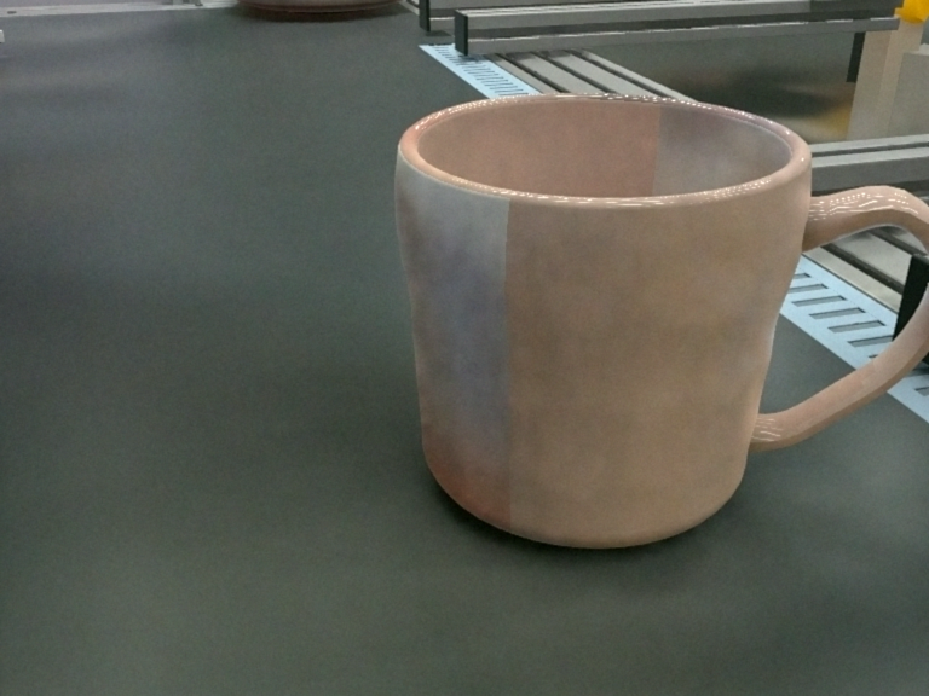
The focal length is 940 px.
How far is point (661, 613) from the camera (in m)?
0.202
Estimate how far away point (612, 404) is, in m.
0.192
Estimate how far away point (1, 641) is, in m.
0.195
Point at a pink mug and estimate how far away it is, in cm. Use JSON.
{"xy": [668, 272], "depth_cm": 17.6}
